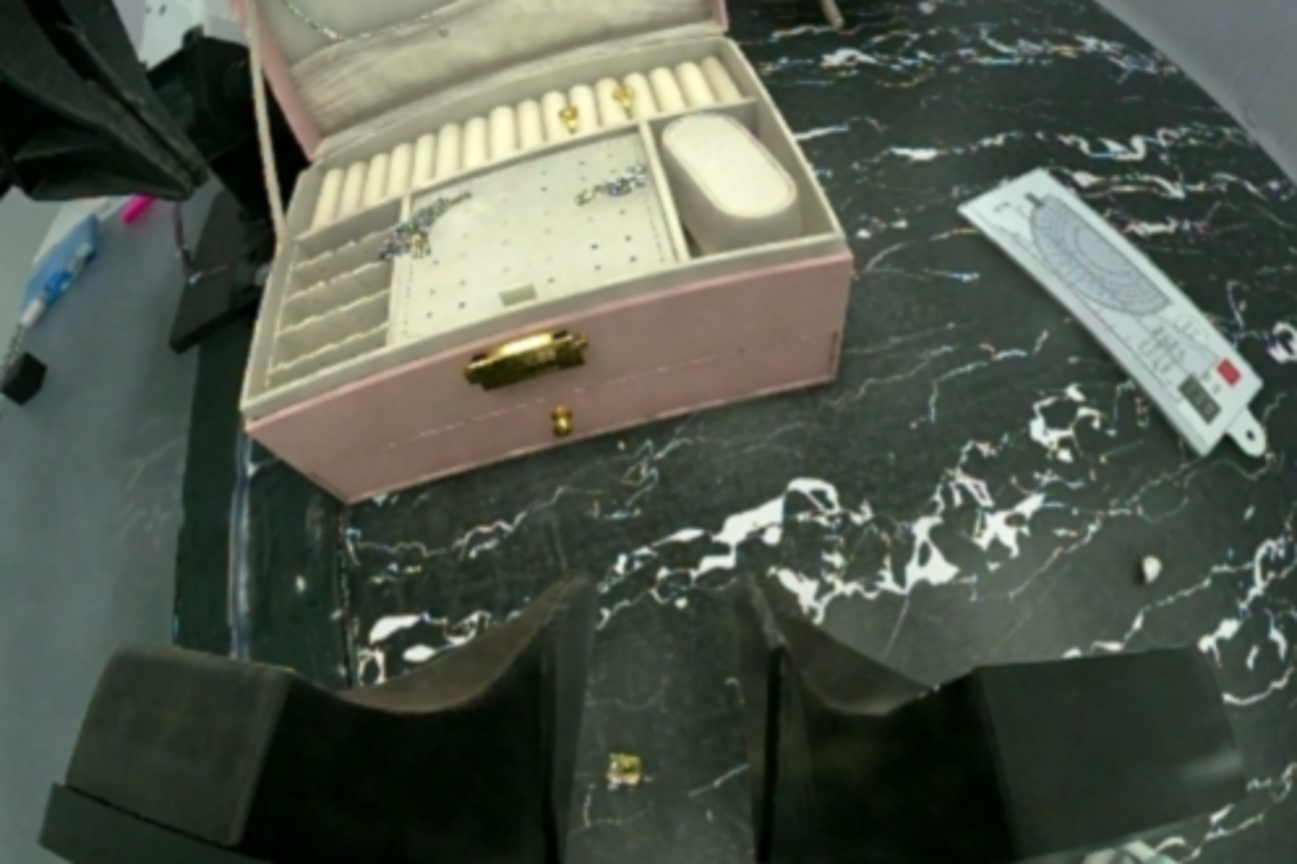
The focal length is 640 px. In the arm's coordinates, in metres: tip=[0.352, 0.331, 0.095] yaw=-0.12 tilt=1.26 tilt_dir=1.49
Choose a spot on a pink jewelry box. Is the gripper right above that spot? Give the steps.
Pink jewelry box: at (455, 110)
Spot straight below the gripper: (704, 637)
Error right in the picture ≈ -0.116 m
Error up in the picture ≈ 0.237 m
Picture right, in the arm's axes = (cos(yaw), sin(yaw)) = (cos(-0.12), sin(-0.12)) = (0.993, -0.120)
Picture up, in the arm's axes = (-sin(yaw), cos(yaw)) = (0.120, 0.993)
Move = error right × picture right + error up × picture up = -0.116 × (0.993, -0.120) + 0.237 × (0.120, 0.993) = (-0.087, 0.249) m
New position = tip + move = (0.352, 0.331) + (-0.087, 0.249) = (0.265, 0.580) m
Length of the move = √((-0.087)² + 0.249²) = 0.264 m
Lined up (within 0.02 m)? 0.264 ≥ 0.02, so no
